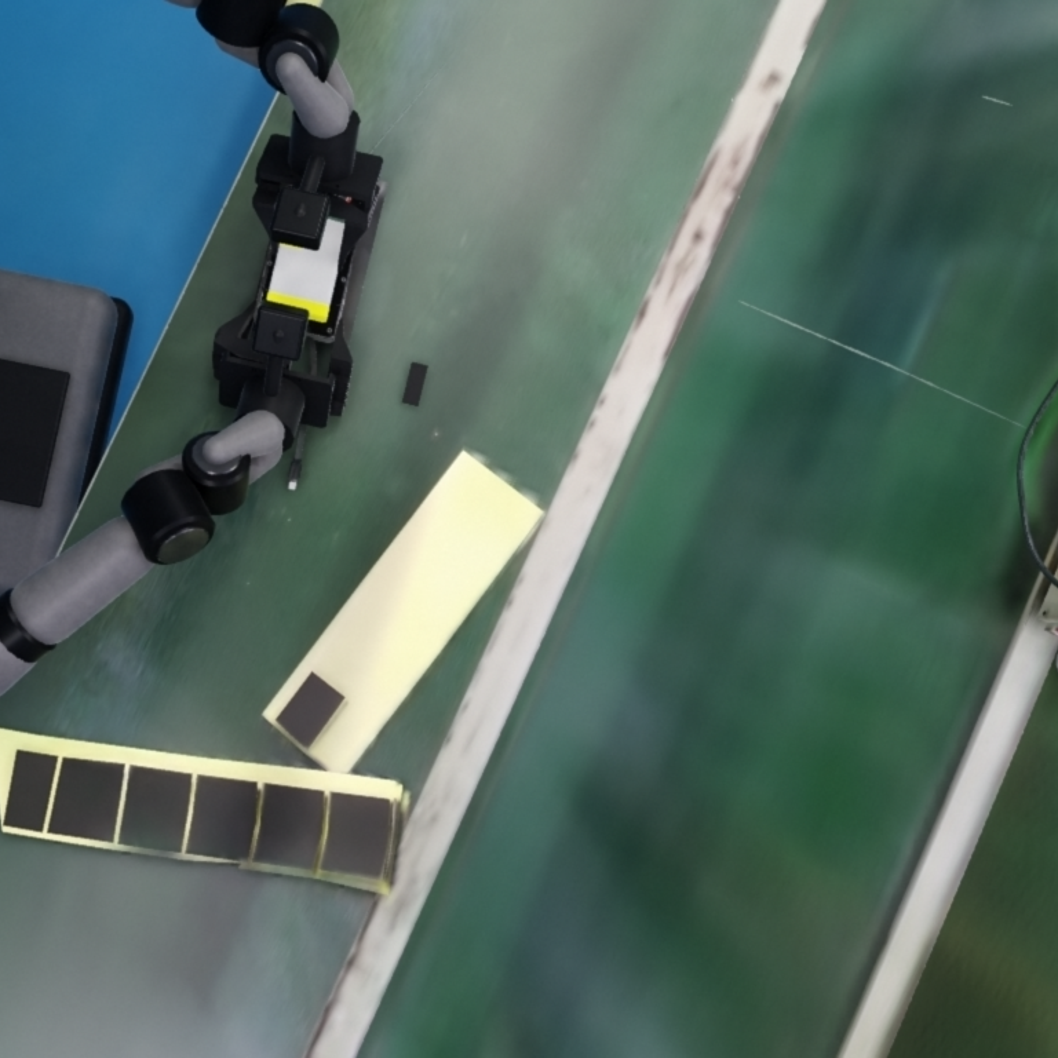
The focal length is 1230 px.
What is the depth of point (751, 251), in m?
1.20
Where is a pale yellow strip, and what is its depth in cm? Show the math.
Position in the image: (269, 799)
Edges: (182, 859), (196, 757)
Size in the image = sqrt((196 - 182)**2 + (859 - 757)**2) = 103 px
Actual size ~ 9.3 cm
Distance = focal length * actual size / size in the image = 1230 * 9.3 / 103 = 111.1 cm
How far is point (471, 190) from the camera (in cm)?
118.7
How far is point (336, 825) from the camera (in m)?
1.13
